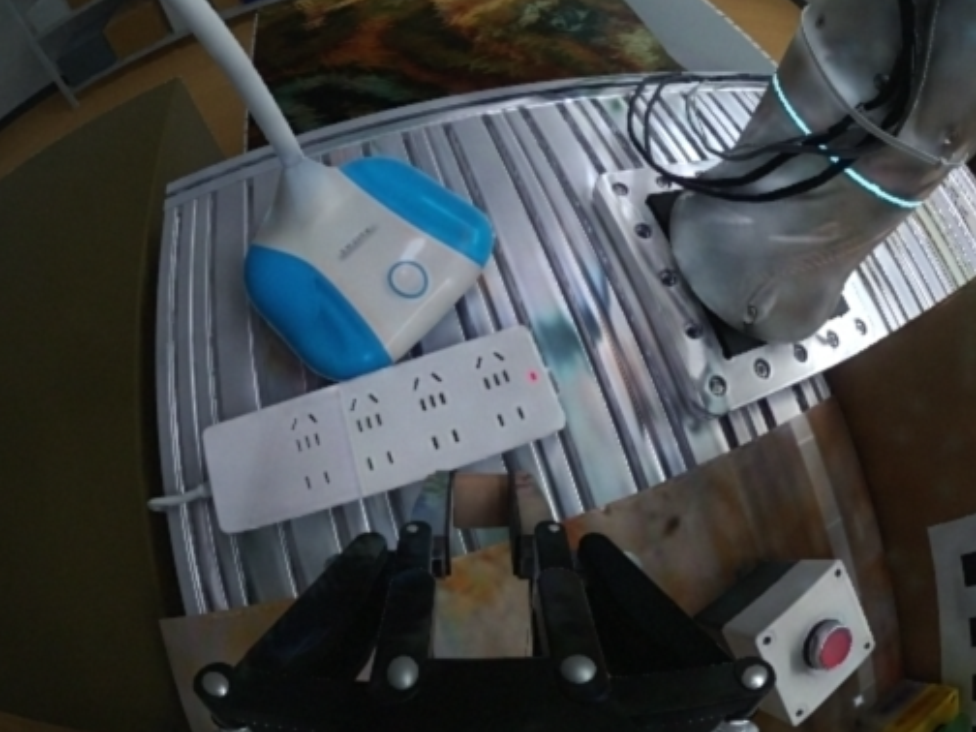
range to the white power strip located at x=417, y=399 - 28.8 centimetres.
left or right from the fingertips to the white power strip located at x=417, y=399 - Left.
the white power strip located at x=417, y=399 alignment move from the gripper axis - Left 3.7 centimetres, down 1.8 centimetres.
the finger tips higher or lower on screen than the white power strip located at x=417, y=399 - Lower.
